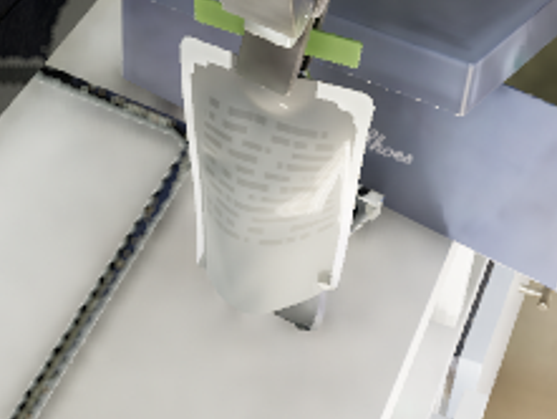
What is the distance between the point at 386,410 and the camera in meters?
0.680

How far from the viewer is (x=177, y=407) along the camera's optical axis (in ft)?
2.173

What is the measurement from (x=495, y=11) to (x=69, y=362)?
0.273 metres

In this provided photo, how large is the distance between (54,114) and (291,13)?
1.429 ft

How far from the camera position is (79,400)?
0.662 meters

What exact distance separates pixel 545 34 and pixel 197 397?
255 mm

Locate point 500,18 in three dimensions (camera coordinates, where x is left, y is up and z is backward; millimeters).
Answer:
(-108, 93, -665)

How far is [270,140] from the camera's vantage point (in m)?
0.504

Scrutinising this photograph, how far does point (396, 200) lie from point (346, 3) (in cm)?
13.4

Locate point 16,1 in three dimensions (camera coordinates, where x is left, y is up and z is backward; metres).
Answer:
(0.147, 0.117, -0.753)

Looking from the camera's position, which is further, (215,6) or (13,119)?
(13,119)

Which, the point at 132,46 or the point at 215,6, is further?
the point at 132,46

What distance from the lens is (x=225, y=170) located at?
20.48 inches

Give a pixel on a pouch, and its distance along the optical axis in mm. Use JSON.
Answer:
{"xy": [281, 258], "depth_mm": 538}

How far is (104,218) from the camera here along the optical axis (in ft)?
2.484

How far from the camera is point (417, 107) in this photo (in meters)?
0.719

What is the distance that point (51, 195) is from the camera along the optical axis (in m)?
0.768
